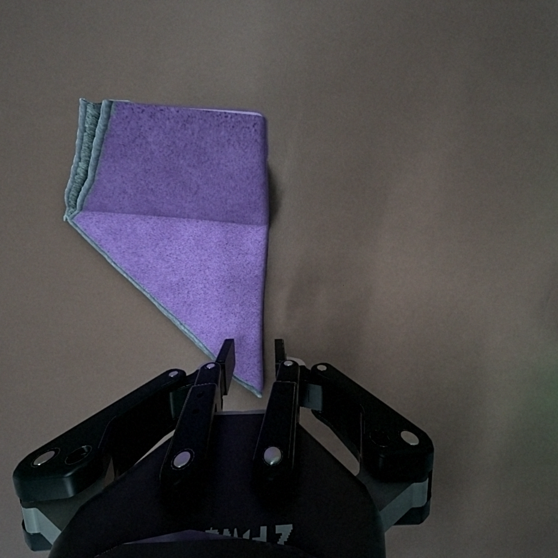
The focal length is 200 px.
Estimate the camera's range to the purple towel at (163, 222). 16.4 cm
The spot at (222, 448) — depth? 6.8 cm
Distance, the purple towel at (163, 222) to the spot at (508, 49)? 33.8 cm
